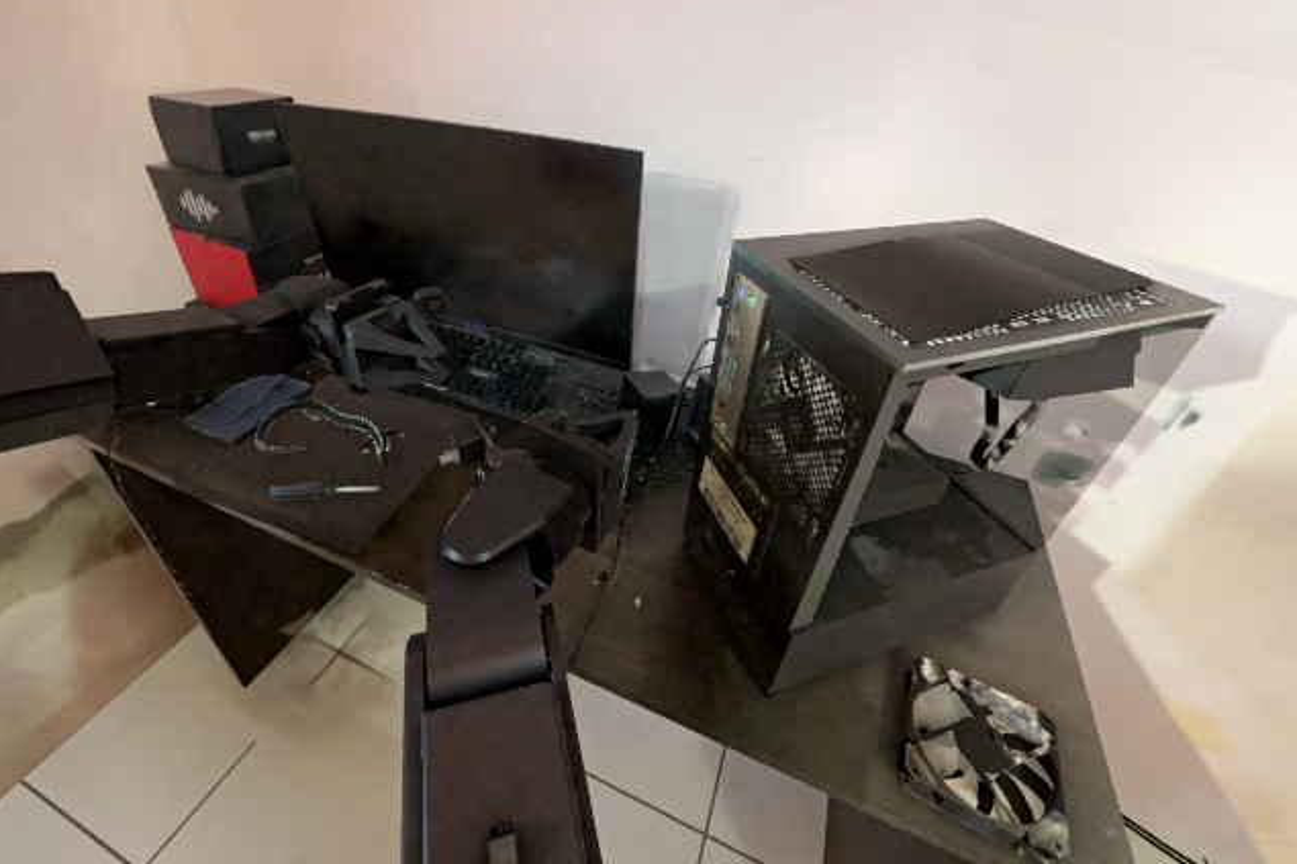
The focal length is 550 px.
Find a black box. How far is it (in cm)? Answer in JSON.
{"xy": [254, 139], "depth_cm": 84.3}
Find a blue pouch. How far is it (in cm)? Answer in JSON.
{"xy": [248, 407], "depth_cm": 82.1}
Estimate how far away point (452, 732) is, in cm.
24.5
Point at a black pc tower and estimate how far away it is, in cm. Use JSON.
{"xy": [928, 499], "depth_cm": 52.9}
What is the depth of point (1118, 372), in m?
0.407
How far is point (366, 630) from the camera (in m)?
1.344
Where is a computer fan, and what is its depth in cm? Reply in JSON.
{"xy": [942, 748], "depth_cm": 48.7}
